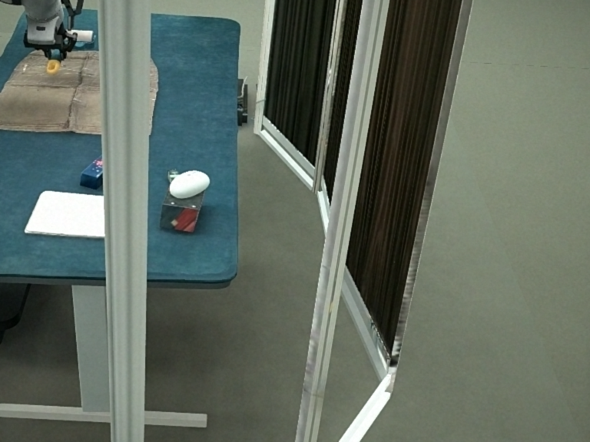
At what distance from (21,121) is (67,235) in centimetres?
53.6

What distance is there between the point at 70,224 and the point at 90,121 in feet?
1.579

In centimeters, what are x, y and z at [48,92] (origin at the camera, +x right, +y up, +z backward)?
(-68.9, 36.0, -245.5)

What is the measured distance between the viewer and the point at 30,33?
6.953 ft

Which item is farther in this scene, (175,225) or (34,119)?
(34,119)

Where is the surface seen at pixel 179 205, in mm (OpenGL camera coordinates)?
(-256, 35, -1944)

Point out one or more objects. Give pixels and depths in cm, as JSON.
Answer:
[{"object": "white rectangular slab", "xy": [80, 218], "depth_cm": 197.6}]

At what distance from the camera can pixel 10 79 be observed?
2.506m

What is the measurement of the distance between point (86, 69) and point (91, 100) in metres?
0.183

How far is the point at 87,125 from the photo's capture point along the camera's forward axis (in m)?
2.328

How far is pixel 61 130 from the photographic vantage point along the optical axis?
2290 mm

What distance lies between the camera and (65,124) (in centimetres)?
231.7

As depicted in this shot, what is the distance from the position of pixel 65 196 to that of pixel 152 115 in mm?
445

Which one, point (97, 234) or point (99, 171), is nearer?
point (97, 234)

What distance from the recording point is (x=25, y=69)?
2561 mm

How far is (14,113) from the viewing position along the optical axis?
7.709ft

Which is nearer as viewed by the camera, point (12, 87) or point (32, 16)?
point (32, 16)

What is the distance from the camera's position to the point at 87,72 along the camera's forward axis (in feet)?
8.416
